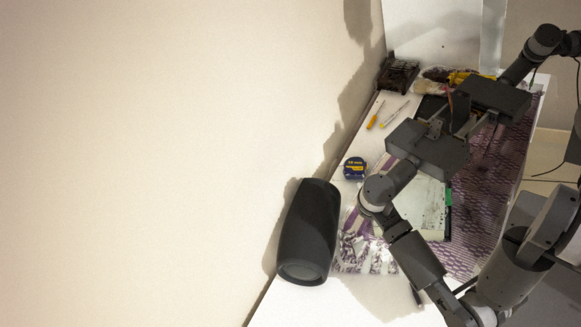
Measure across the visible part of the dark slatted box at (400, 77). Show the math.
True size: about 10.5 cm
Endpoints: (380, 74), (413, 80)
Apparent size = sqrt((413 - 380)^2 + (80 - 74)^2) = 34 px
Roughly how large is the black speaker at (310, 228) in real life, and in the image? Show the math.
True size: about 25.8 cm
Endpoints: (298, 284), (321, 178)
Apparent size = sqrt((321 - 298)^2 + (284 - 178)^2) = 108 px
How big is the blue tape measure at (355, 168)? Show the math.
True size: about 6.4 cm
Endpoints: (343, 167), (367, 169)
Apparent size = sqrt((367 - 343)^2 + (169 - 167)^2) = 24 px
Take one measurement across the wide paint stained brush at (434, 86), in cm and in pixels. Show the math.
True size: about 9.6 cm
Endpoints: (414, 85), (446, 88)
Apparent size = sqrt((446 - 414)^2 + (88 - 85)^2) = 32 px
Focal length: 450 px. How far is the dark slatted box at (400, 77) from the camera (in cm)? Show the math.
Distance = focal length * true size / apparent size = 450 * 10.5 / 34 = 139.0 cm
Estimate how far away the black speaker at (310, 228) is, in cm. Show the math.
Distance = focal length * true size / apparent size = 450 * 25.8 / 108 = 107.5 cm
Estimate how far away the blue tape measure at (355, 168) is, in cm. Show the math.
Distance = focal length * true size / apparent size = 450 * 6.4 / 24 = 120.0 cm
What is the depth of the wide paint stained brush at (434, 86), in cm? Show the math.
Distance = focal length * true size / apparent size = 450 * 9.6 / 32 = 135.0 cm
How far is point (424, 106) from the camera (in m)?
1.352
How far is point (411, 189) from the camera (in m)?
1.118
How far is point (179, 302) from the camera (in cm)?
85.0
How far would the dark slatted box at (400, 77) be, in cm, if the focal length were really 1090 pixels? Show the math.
Distance = focal length * true size / apparent size = 1090 * 10.5 / 34 = 336.6 cm
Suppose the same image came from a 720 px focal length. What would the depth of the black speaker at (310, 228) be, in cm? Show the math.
Distance = focal length * true size / apparent size = 720 * 25.8 / 108 = 172.0 cm
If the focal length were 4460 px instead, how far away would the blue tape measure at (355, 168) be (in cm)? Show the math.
Distance = focal length * true size / apparent size = 4460 * 6.4 / 24 = 1189.3 cm
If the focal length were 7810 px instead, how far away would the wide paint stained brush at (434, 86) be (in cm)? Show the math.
Distance = focal length * true size / apparent size = 7810 * 9.6 / 32 = 2343.0 cm
